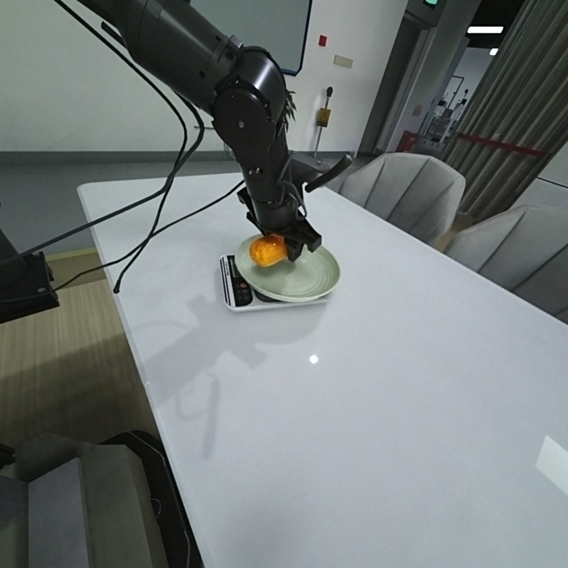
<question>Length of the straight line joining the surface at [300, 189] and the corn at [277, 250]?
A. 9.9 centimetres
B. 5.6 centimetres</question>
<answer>A.</answer>
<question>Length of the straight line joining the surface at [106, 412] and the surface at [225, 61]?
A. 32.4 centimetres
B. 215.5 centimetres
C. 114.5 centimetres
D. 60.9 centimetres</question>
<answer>C.</answer>
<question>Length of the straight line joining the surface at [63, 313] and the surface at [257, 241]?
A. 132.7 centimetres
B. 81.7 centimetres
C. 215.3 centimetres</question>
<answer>A.</answer>
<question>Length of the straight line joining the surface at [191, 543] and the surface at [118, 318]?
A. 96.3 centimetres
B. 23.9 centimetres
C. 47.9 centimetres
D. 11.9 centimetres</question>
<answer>A.</answer>
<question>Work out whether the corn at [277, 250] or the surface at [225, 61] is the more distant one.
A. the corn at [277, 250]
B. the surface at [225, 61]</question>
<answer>A.</answer>
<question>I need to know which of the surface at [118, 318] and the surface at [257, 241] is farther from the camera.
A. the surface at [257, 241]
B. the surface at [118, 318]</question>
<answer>B.</answer>
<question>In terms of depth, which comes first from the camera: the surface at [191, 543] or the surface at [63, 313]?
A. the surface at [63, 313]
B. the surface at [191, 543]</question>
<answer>B.</answer>
